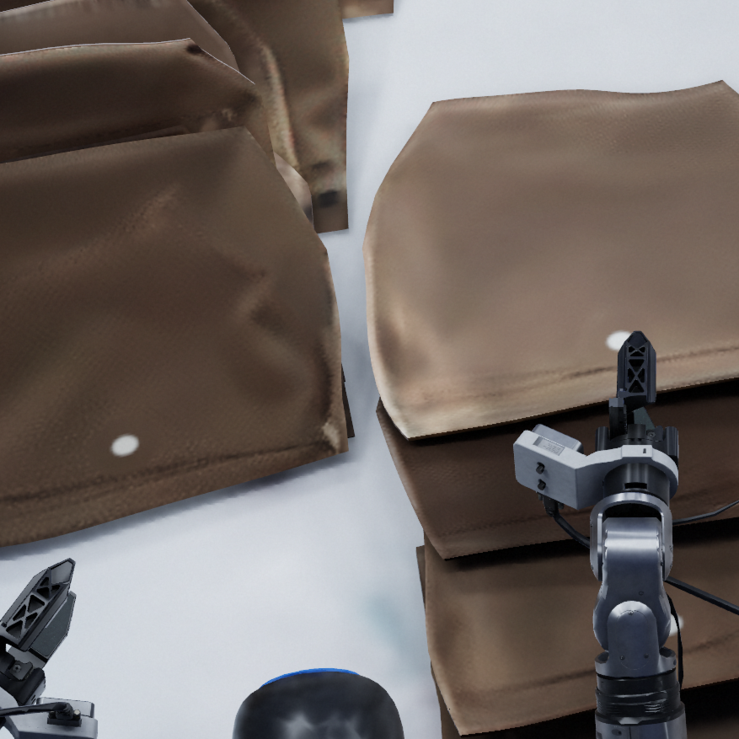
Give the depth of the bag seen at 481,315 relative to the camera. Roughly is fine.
The distance between the lens and the bag seen at 481,315 is 2.5 m.
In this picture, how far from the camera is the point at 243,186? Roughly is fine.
The range from the camera to the point at 243,186 is 2.5 m.
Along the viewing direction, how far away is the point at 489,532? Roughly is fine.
The point at 489,532 lies at roughly 2.4 m from the camera.
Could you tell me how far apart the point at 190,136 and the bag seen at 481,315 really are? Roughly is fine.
Straight-line distance, the point at 190,136 to the bag seen at 481,315: 0.3 m.
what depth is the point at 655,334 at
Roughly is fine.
The distance between the lens and the point at 655,334 is 2.5 m.
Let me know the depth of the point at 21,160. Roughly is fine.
The point at 21,160 is at a depth of 2.5 m.
